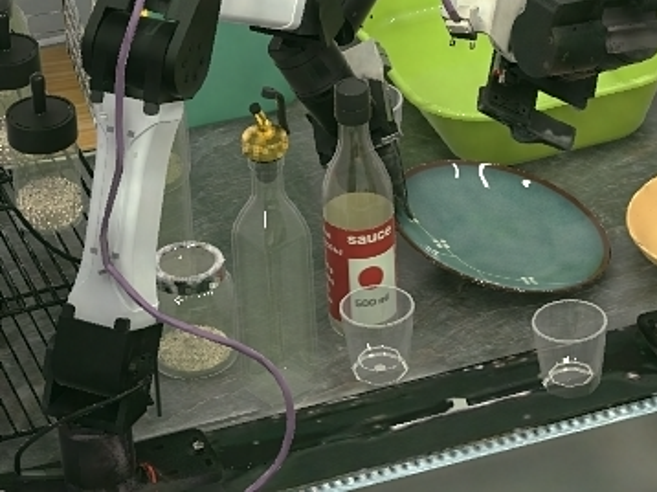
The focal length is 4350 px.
At full length, the clear cup at x=386, y=311 measures close to 0.3ft.
Width-wise, the clear cup at x=386, y=311 comes in at 0.2ft.
In this image, the depth of the clear cup at x=386, y=311 is roughly 12.6ft.
The teal plate at x=489, y=202 and the sauce bottle at x=369, y=224 are 0.8ft apart.
